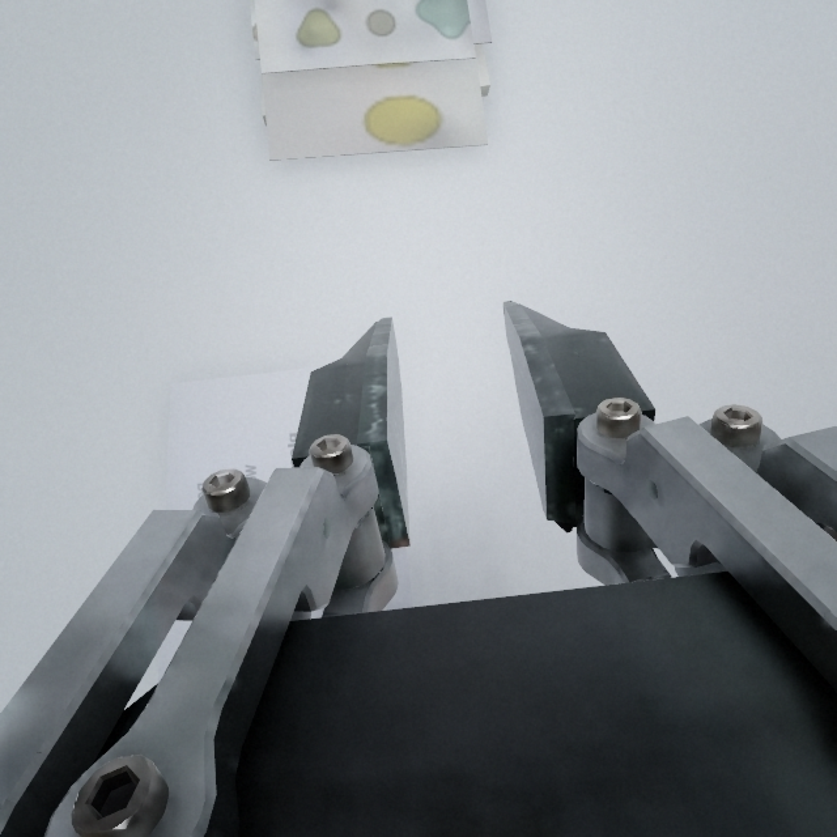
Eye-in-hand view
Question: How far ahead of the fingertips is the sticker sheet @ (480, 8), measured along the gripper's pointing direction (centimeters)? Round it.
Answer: 12

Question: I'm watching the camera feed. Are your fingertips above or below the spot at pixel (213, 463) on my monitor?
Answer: above

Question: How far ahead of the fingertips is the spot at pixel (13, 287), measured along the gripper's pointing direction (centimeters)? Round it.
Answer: 6

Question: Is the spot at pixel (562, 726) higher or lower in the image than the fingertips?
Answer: lower

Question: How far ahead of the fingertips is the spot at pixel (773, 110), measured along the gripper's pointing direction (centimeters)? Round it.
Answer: 11

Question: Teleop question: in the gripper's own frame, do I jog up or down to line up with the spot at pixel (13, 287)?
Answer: down

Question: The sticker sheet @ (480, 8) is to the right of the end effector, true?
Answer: yes

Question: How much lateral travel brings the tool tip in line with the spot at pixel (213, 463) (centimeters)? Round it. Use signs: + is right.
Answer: -7

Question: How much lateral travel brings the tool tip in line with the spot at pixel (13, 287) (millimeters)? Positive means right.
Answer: -134

